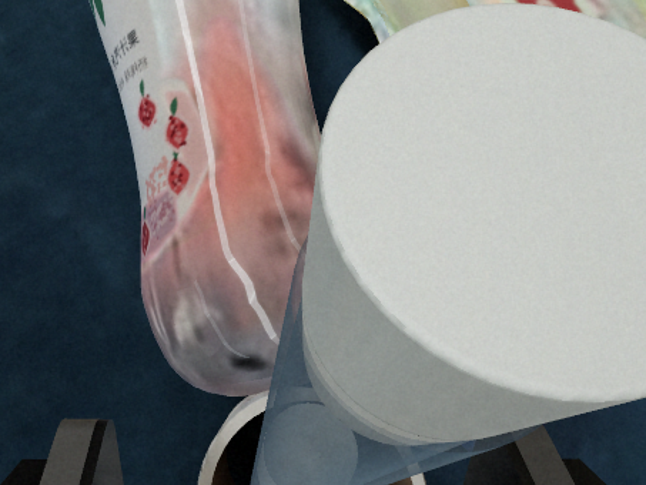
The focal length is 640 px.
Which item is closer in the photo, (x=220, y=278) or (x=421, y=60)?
(x=421, y=60)

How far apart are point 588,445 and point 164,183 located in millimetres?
172

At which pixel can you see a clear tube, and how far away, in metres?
(300,418), 0.056 metres

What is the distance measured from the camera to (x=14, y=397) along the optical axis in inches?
8.45

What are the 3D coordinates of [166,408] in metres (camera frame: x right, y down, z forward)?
(-0.055, 0.059, 0.220)

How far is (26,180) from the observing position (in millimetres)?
224

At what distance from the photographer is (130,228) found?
226 mm

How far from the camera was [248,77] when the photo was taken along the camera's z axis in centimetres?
17.6

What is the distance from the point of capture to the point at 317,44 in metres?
0.242

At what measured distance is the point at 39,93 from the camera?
22.8 cm

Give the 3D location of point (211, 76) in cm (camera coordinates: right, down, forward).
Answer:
(-3.0, -4.5, 17.3)

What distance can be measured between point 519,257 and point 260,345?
0.464 ft

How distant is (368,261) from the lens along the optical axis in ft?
0.089

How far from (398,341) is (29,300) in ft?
0.723

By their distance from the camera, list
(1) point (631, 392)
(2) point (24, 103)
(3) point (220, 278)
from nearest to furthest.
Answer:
(1) point (631, 392), (3) point (220, 278), (2) point (24, 103)

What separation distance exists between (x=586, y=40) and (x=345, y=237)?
16 millimetres

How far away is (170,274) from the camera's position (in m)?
0.169

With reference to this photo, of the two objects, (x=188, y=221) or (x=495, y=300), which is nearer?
(x=495, y=300)
